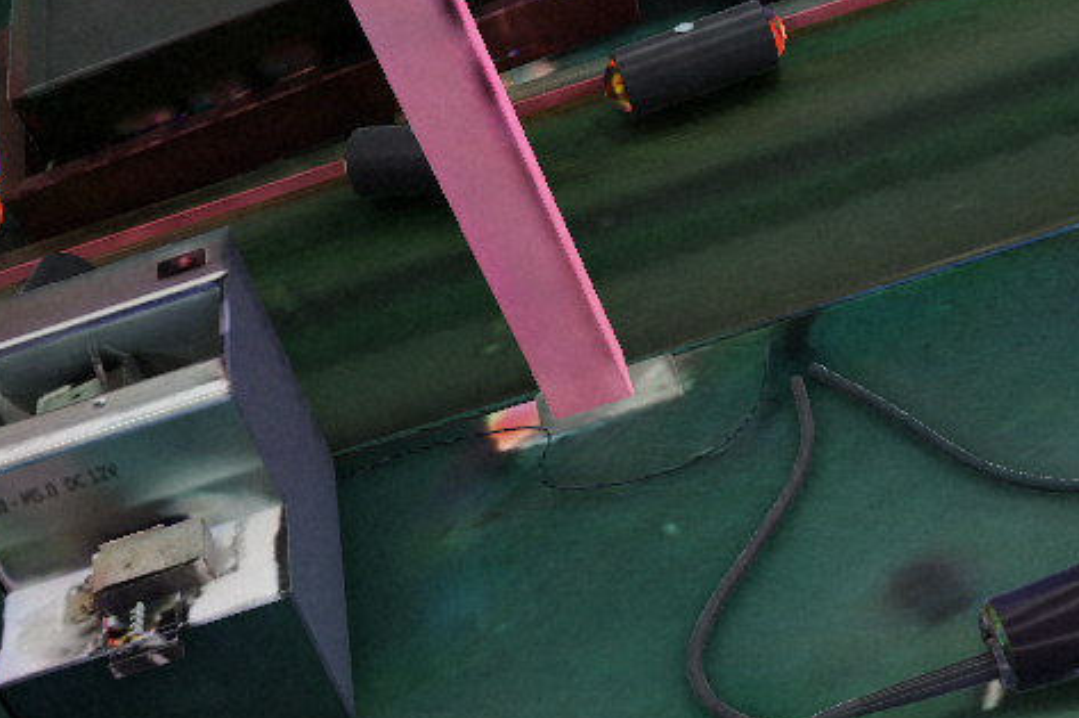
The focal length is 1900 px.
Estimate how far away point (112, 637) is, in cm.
78.4
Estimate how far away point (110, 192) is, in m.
1.25
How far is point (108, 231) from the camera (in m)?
1.24
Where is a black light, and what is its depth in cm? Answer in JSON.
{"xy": [662, 83], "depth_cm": 115.5}
